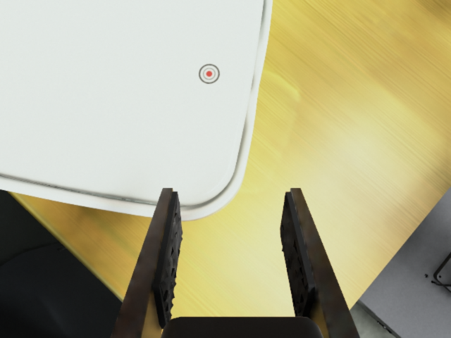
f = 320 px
Q: Please say if the surface at column 255, row 304 is on the left or right of the tool.
A: right
Q: What is the fingertip distance to the surface at column 266, row 143 (centimeters)? A rough figure will do. Number only.
A: 41
Q: Is the surface at column 118, row 63 less than 30 centimetres from where the fingers end?
A: yep
Q: Is the surface at column 255, row 304 beyond where the jaws end up after a 30 centimetres advance along their pointing direction?
A: nope
